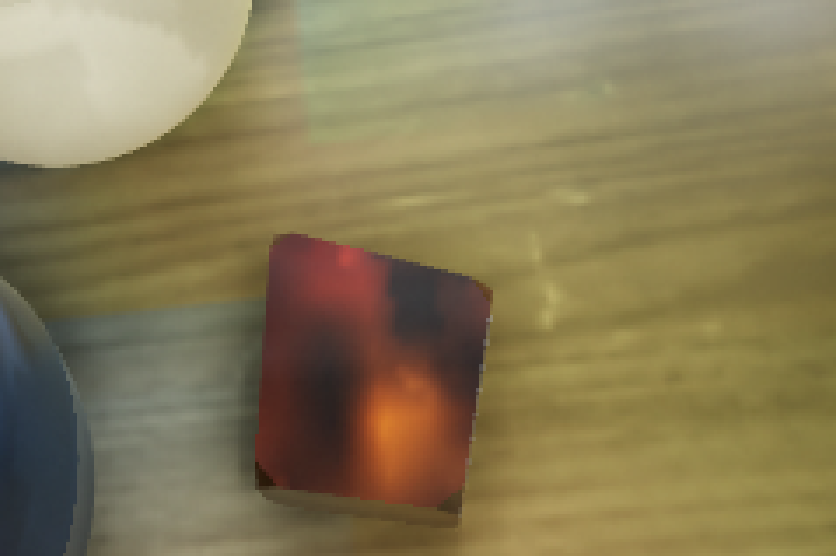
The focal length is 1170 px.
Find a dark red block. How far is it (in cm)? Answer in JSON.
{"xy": [362, 407], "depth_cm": 19.5}
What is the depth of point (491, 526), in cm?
20.4
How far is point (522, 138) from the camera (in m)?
0.233
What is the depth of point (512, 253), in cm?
22.4
